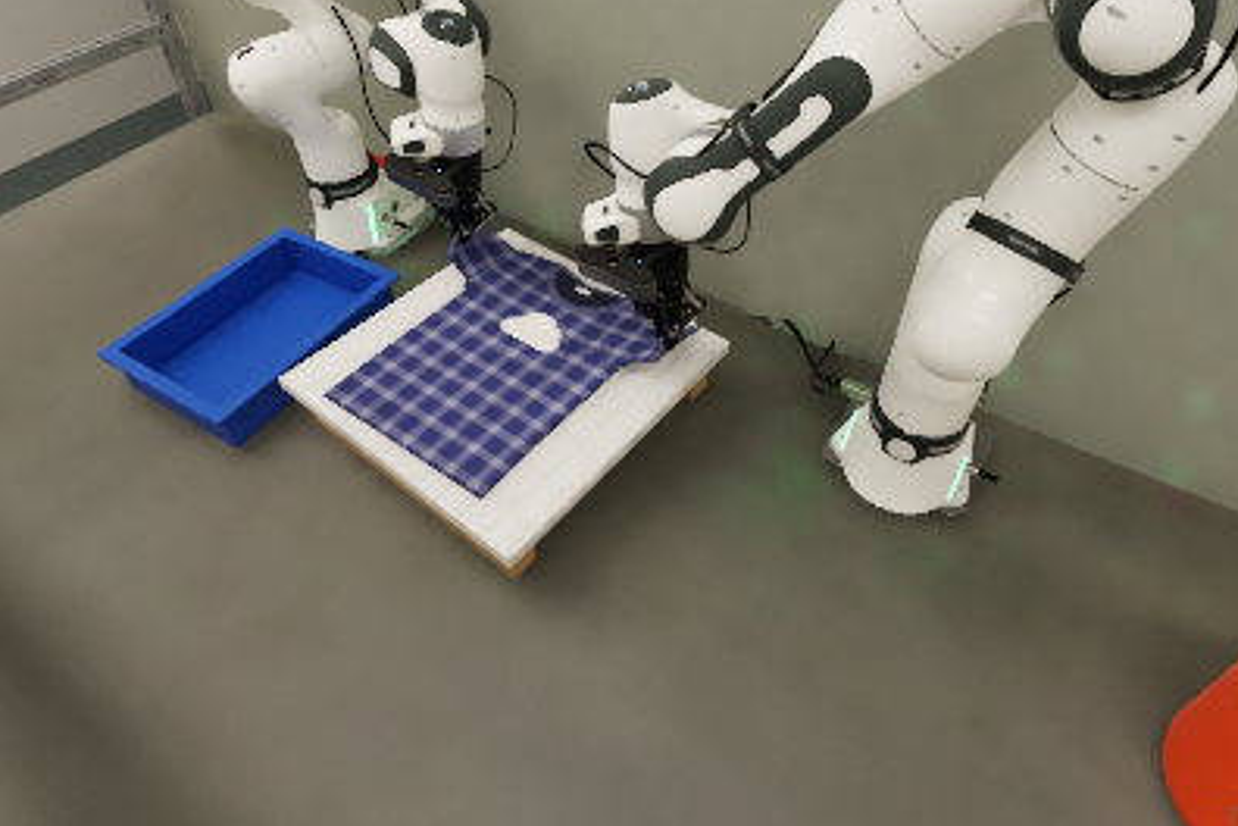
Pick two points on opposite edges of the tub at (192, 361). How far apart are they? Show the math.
True size ≈ 37.6 cm
Edges: (162, 406), (343, 250)
Size in pixels = sqrt((343 - 162)^2 + (406 - 250)^2) = 239 px
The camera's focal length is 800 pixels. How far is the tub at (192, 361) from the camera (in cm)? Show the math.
Distance = focal length * true size / size in pixels = 800 * 37.6 / 239 = 125.9 cm
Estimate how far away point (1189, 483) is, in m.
1.086
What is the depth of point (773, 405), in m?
1.217
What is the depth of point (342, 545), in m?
1.054
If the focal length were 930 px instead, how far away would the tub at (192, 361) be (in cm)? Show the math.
Distance = focal length * true size / size in pixels = 930 * 37.6 / 239 = 146.3 cm
